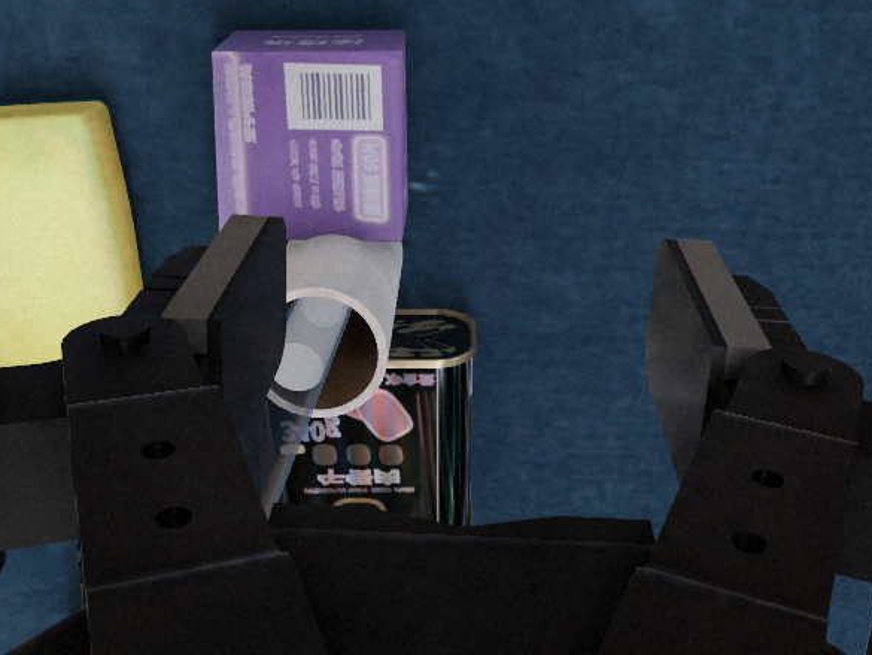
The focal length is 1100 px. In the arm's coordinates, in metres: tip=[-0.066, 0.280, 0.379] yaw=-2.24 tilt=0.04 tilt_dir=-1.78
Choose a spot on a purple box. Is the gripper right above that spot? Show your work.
Purple box: at (330, 149)
Going straight down, the gripper lands at: (452, 11)
Gap right in the picture: about -0.041 m
Gap up in the picture: about -0.045 m
Picture right, in the arm's axes = (cos(yaw), sin(yaw)) = (cos(-2.24), sin(-2.24)) = (-0.620, -0.784)
Picture up, in the arm's axes = (-sin(yaw), cos(yaw)) = (0.784, -0.620)
Move = gap right * picture right + gap up * picture up = -0.041 * (-0.620, -0.784) + (-0.045) * (0.784, -0.620) = (-0.010, 0.060) m
Target = tip + move = (-0.066, 0.280) + (-0.010, 0.060) = (-0.076, 0.340) m
Length of the move = sqrt((-0.010)^2 + 0.060^2) = 0.061 m
Lined up (within 0.02 m)? 0.061 >= 0.02, so no
